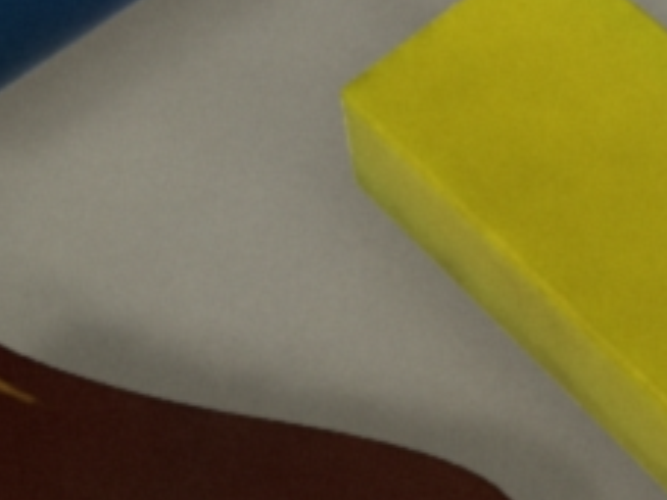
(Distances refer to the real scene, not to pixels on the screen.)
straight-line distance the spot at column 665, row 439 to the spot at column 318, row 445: 3 cm.
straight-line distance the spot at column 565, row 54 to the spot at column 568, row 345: 3 cm.
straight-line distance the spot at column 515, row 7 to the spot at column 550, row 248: 3 cm.
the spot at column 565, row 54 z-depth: 12 cm.
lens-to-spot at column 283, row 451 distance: 11 cm.
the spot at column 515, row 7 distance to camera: 12 cm.
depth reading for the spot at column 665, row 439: 10 cm.
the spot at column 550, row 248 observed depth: 11 cm.
